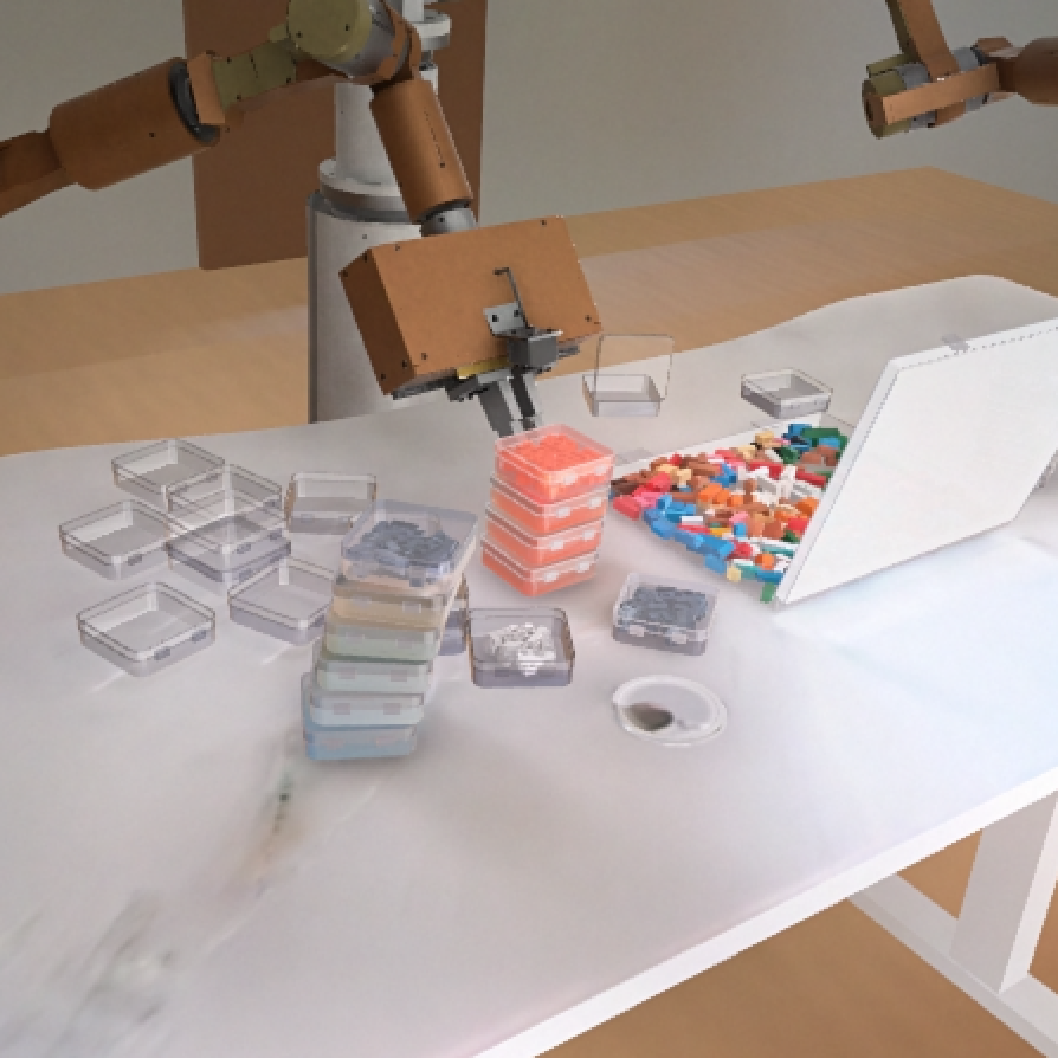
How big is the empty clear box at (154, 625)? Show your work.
Actual span: about 6.2 cm
Endpoints: (93, 653), (203, 604)
Span in the image = sqrt((203 - 93)^2 + (653 - 604)^2) = 120 px
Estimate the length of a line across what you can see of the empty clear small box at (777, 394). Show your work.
Actual span: about 6.7 cm
Endpoints: (743, 399), (827, 387)
Span in the image = sqrt((827 - 743)^2 + (399 - 387)^2) = 85 px
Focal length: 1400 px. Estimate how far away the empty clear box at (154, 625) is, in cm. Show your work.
Depth = focal length * actual span / span in the image = 1400 * 6.2 / 120 = 72.3 cm
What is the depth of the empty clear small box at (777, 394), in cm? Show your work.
Depth = focal length * actual span / span in the image = 1400 * 6.7 / 85 = 110.4 cm
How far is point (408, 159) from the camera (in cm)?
88.4
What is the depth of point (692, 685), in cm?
75.5
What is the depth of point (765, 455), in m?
1.006
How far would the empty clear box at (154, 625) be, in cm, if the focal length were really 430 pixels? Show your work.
Depth = focal length * actual span / span in the image = 430 * 6.2 / 120 = 22.2 cm
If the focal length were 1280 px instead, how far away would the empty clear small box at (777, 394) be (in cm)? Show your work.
Depth = focal length * actual span / span in the image = 1280 * 6.7 / 85 = 100.9 cm
